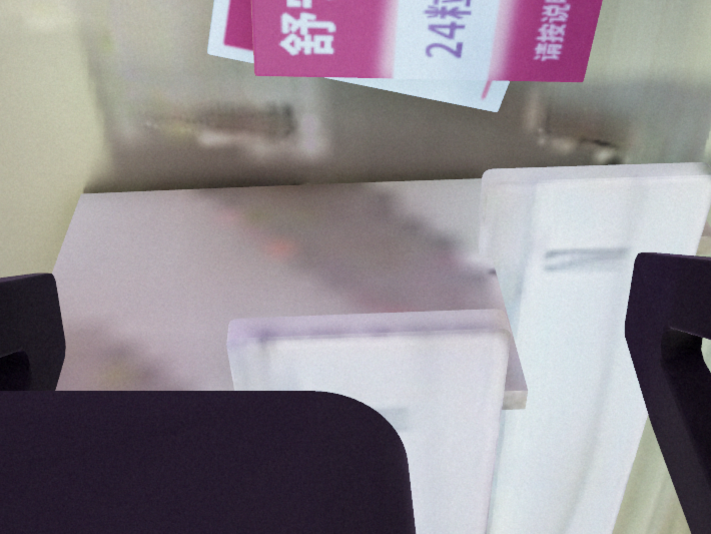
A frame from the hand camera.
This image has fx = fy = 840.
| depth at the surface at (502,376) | 200 millimetres |
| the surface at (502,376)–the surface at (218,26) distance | 108 millimetres |
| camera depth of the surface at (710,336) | 105 millimetres |
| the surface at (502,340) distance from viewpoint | 192 millimetres |
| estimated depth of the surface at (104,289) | 248 millimetres |
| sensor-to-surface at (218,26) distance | 204 millimetres |
